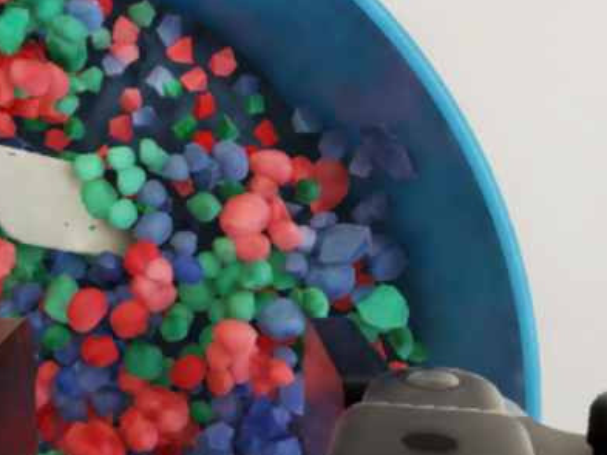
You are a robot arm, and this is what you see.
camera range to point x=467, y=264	14 cm
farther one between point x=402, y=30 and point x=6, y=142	Point x=6, y=142
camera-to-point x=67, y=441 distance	15 cm
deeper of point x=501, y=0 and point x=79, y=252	Point x=501, y=0
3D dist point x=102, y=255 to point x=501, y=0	10 cm
